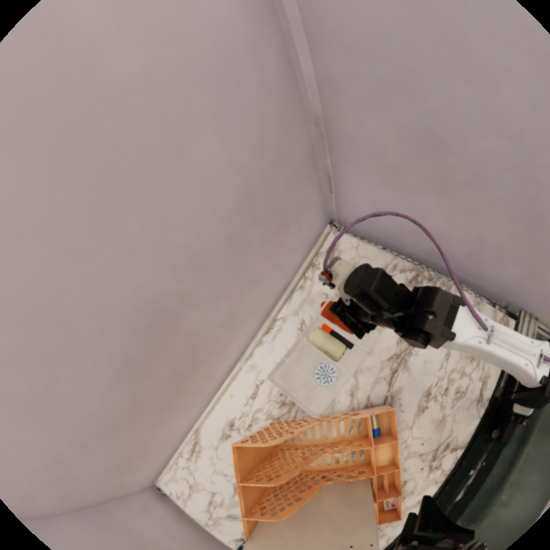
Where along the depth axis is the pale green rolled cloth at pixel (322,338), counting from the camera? 63.7 cm, roughly.
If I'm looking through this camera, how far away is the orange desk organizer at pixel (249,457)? The orange desk organizer at pixel (249,457) sits about 40.9 cm away.
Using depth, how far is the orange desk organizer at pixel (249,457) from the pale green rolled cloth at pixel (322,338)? Approximately 35.4 cm.
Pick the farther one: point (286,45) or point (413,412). Point (413,412) is farther.
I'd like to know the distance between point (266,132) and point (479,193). About 43.6 cm, straight-line.
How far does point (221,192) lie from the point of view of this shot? Maybe 36.6 cm.
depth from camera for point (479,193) Its depth is about 36.2 cm.
